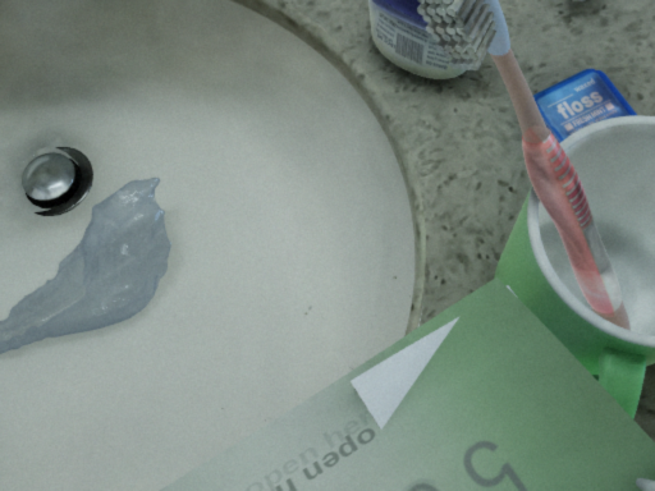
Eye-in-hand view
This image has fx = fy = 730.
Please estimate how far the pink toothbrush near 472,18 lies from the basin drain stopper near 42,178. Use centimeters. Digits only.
39.2
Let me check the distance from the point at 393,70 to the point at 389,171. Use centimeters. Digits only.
5.5
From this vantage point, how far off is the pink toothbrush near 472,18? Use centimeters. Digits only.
16.9
